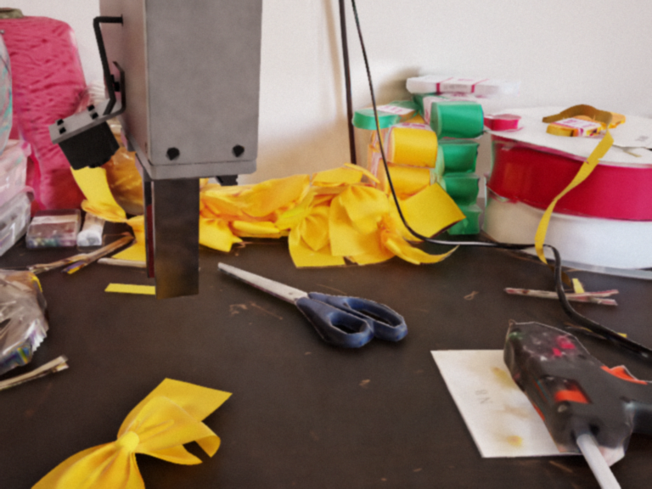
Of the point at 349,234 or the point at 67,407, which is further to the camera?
the point at 349,234

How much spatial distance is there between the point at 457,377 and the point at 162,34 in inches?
9.50

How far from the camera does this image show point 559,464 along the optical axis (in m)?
0.318

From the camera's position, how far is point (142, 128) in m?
0.275

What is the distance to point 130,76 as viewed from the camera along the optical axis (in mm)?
291

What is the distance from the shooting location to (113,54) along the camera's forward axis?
1.103 ft

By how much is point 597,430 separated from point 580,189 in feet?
0.853

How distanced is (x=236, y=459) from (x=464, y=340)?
0.174 meters

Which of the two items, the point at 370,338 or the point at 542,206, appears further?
the point at 542,206

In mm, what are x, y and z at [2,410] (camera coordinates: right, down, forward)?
(-158, 81, 330)

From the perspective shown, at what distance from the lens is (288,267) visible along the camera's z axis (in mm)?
506

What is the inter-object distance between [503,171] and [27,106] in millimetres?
388

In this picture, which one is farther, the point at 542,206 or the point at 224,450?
the point at 542,206

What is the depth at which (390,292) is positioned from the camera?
1.567ft

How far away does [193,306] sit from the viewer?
0.441 metres

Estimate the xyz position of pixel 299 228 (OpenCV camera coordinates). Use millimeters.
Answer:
(-22, -13, 549)

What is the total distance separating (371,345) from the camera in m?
0.408

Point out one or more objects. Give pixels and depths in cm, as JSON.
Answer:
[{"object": "shiny whitish strip", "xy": [16, 379], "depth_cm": 35.1}, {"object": "black glue gun", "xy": [579, 396], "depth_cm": 32.9}, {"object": "thin yellow ribbon", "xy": [590, 111], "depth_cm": 59.3}, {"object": "yellow bow", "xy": [177, 401], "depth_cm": 33.1}, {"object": "glue gun cord", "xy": [463, 243], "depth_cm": 53.9}]
